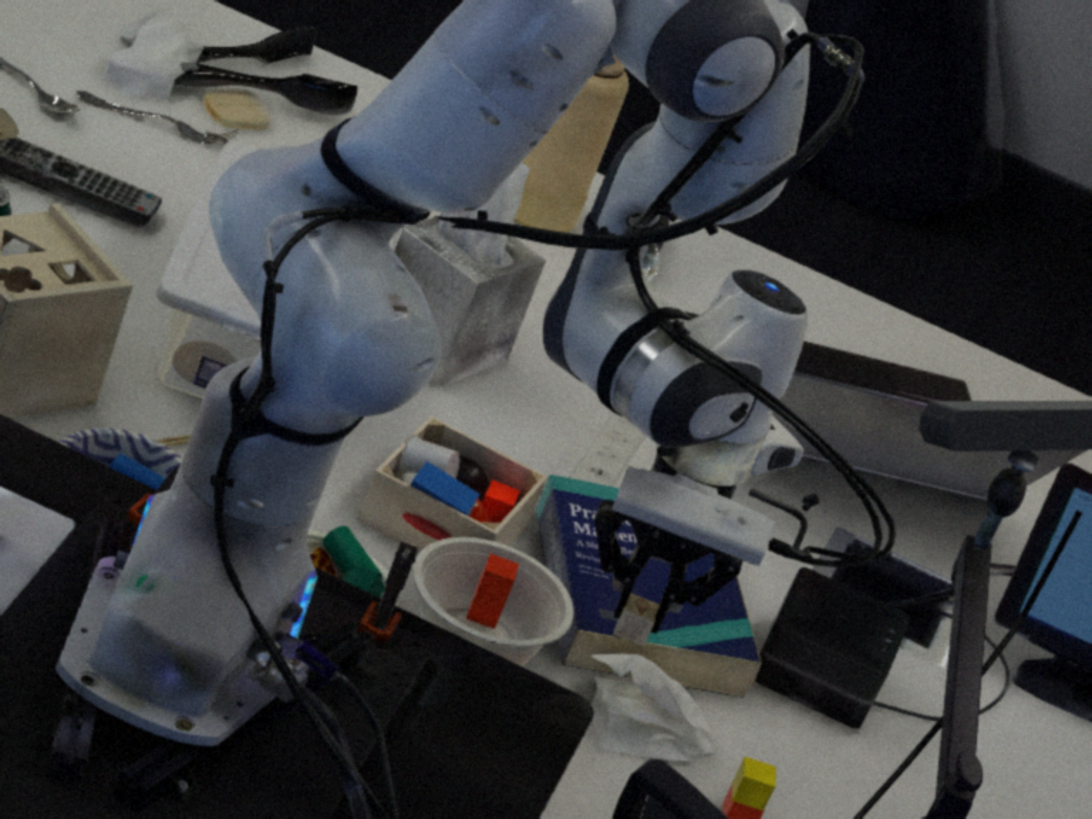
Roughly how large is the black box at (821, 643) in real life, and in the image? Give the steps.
Actual span ≈ 11.9 cm
Endpoints: (773, 621), (888, 674)
Apparent span = √((888 − 773)² + (674 − 621)²) = 127 px
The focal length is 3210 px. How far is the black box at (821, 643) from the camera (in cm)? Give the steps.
Depth = focal length × actual span ÷ apparent span = 3210 × 11.9 ÷ 127 = 300.8 cm
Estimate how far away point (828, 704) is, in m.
3.048
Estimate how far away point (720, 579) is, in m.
2.795
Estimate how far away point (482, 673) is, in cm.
269.3
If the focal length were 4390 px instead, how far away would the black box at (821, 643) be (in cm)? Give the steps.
Depth = focal length × actual span ÷ apparent span = 4390 × 11.9 ÷ 127 = 411.3 cm
